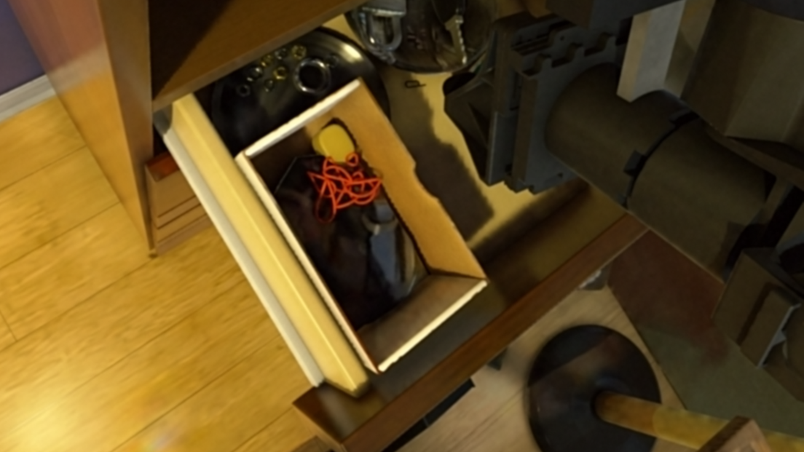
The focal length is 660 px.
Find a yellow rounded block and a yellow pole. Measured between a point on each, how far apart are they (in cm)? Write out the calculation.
Yellow rounded block: at (325, 145), depth ≈ 42.5 cm
Yellow pole: at (603, 388), depth ≈ 147.7 cm
Gap across the image ≈ 83.1 cm
Depth gap = 147.7 − 42.5 = 105.2 cm
Straight-line distance = √(gap across the image² + depth gap²) = √(83.1² + 105.2²) = 134.1 cm
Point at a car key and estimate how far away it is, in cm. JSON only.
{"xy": [451, 11], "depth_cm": 47.9}
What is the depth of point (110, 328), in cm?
130.1
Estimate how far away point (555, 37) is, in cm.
30.8
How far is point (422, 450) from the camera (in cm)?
140.1
